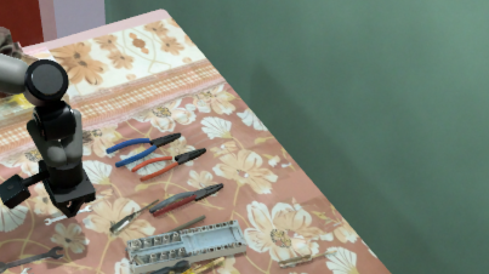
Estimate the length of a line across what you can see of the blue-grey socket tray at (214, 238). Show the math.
Physical size ≈ 20.9 cm
Edges: (129, 257), (243, 234)
Apparent size = √((243 - 129)² + (257 - 234)²) = 116 px
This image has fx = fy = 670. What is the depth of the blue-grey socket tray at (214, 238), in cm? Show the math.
Distance = focal length × physical size / apparent size = 670 × 20.9 / 116 = 120.7 cm
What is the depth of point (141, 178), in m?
1.290
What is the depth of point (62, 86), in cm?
100.9
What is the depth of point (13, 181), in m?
1.074
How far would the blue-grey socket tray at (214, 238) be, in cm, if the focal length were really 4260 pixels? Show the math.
Distance = focal length × physical size / apparent size = 4260 × 20.9 / 116 = 767.5 cm
